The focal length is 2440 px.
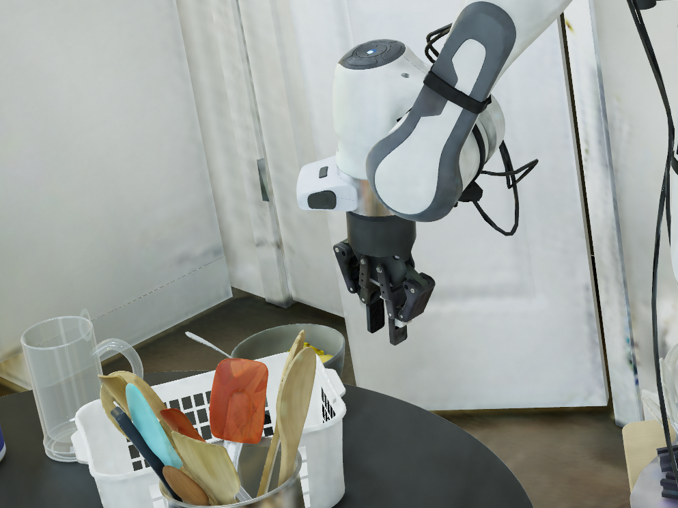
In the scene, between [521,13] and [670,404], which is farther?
[670,404]

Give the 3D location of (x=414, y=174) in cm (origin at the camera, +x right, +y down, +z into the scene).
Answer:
(7.5, -7.9, 241.6)

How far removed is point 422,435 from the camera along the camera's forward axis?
9.151ft

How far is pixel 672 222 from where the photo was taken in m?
2.282

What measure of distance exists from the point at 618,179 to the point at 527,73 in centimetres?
23.7

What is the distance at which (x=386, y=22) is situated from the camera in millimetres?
4131

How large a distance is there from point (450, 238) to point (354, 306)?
8.97 inches

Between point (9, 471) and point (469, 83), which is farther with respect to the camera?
point (9, 471)

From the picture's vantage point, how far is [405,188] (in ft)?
7.955

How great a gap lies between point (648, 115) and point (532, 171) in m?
0.296

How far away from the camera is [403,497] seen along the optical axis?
2.665 metres

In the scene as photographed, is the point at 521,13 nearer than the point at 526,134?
Yes

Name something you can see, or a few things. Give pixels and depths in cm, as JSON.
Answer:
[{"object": "orange spatula", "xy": [233, 386], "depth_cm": 249.2}, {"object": "wooden spatula", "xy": [210, 472], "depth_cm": 234.0}, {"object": "brown spoon", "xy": [190, 496], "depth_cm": 238.0}, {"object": "wooden utensil", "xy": [304, 362], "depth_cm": 241.4}, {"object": "turquoise utensil", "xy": [150, 428], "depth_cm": 236.3}]

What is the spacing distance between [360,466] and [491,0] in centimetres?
64.4

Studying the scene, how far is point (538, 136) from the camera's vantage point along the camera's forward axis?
416.0cm

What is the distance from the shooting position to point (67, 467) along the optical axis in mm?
2855

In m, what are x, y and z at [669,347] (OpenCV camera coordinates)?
(0.562, 0.158, 4.142)

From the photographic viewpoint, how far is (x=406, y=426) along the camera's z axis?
110.84 inches
